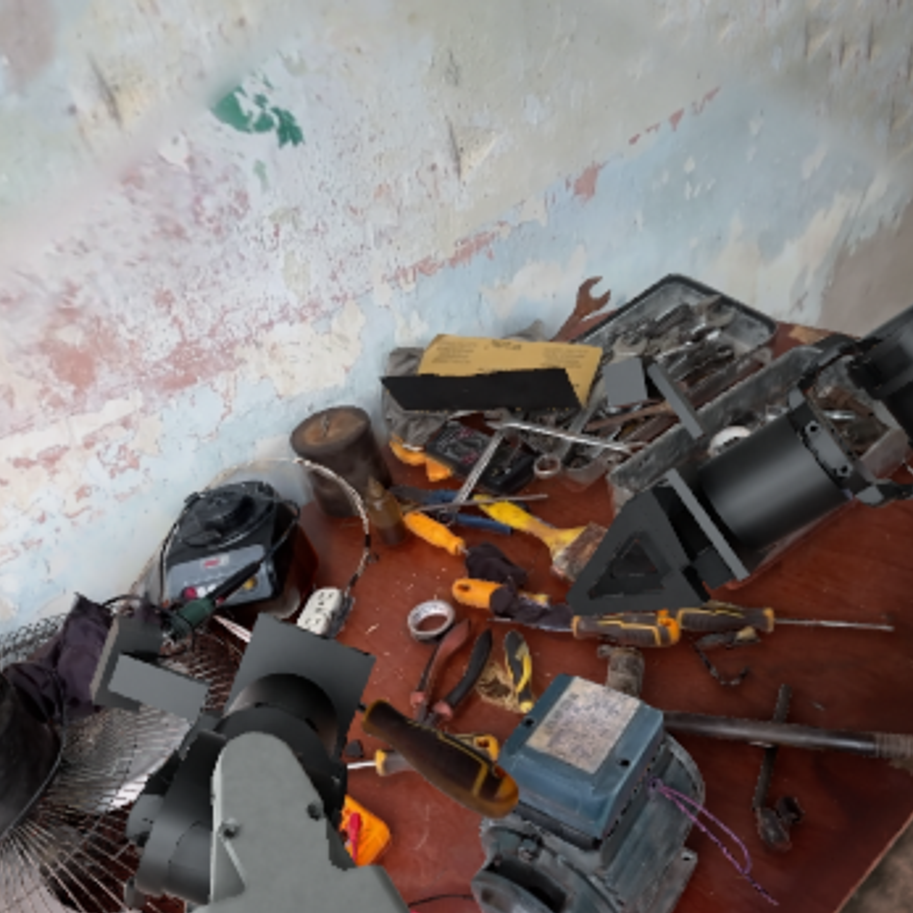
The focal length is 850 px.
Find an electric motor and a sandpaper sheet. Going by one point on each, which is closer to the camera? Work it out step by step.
Electric motor: at (569, 732), depth ≈ 52.2 cm
Sandpaper sheet: at (482, 388), depth ≈ 92.1 cm
Comparison: 52.2 < 92.1
Closer: electric motor
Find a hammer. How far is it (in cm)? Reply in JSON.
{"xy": [790, 735], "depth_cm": 62.0}
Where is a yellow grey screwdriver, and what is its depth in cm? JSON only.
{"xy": [722, 622], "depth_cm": 72.2}
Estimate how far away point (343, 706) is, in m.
0.441
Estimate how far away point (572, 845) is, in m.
0.495
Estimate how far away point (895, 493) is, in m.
0.429
